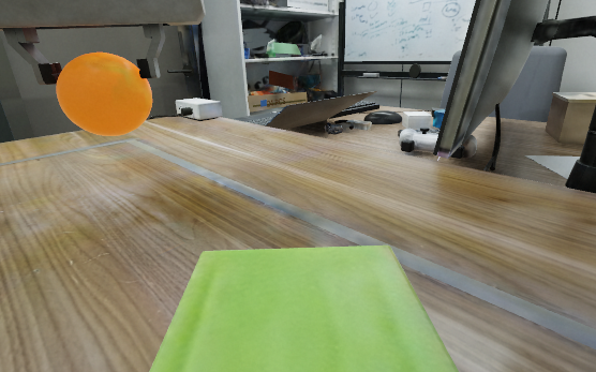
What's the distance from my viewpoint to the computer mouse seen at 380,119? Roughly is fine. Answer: 0.97 meters from the camera.
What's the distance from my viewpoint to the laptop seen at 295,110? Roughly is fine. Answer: 0.82 meters from the camera.
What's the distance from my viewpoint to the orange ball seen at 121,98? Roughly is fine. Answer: 0.28 meters from the camera.
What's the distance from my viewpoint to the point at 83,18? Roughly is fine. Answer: 0.26 meters from the camera.
